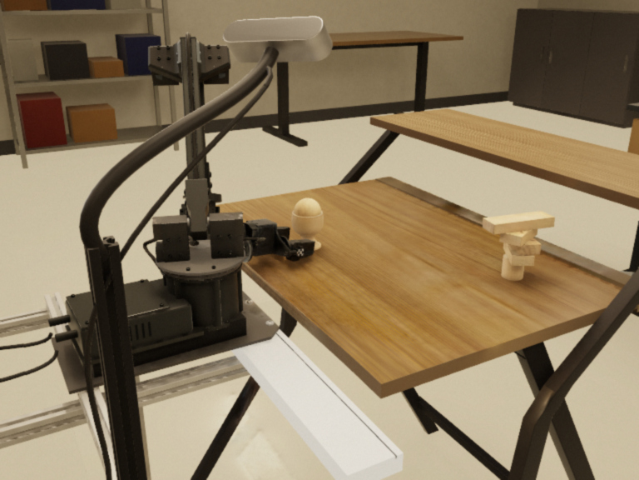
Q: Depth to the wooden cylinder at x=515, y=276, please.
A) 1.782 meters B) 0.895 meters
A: B) 0.895 meters
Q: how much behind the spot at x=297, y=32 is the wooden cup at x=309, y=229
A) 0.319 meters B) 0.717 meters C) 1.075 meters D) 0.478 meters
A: D) 0.478 meters
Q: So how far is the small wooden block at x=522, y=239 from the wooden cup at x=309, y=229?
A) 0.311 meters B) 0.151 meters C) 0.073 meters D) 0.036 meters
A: A) 0.311 meters
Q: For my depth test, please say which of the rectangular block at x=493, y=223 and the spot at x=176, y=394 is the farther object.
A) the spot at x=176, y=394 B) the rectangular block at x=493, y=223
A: B) the rectangular block at x=493, y=223
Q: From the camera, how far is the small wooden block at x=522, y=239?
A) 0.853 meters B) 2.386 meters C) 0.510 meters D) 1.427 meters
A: A) 0.853 meters
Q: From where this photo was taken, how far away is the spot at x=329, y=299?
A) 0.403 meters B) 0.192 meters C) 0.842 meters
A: C) 0.842 meters
